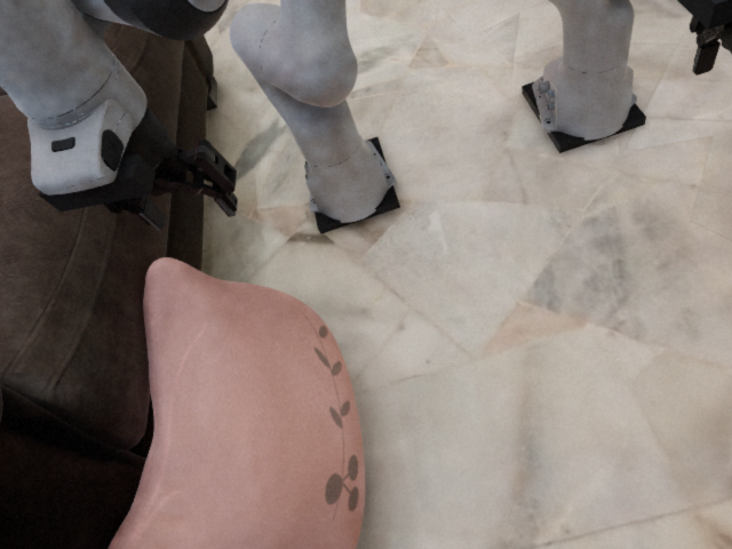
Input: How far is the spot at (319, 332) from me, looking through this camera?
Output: 773 millimeters
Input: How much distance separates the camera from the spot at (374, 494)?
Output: 757 millimeters
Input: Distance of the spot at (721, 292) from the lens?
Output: 773 millimeters
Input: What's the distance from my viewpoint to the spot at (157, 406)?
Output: 613 millimeters
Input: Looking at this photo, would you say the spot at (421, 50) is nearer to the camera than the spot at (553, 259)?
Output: no
